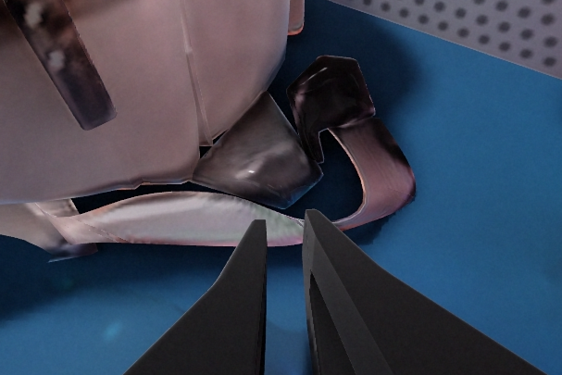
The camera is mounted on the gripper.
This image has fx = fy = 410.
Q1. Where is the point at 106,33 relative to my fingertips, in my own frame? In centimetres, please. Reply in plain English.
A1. 4.2 centimetres to the left, 4.2 centimetres up and 2.2 centimetres forward, gripper frame.

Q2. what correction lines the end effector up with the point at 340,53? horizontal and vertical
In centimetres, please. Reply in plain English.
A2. Adjust 3.8 centimetres to the right and 0.2 centimetres up.

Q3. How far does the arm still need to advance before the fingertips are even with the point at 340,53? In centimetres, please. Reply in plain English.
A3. It's 14.5 centimetres.

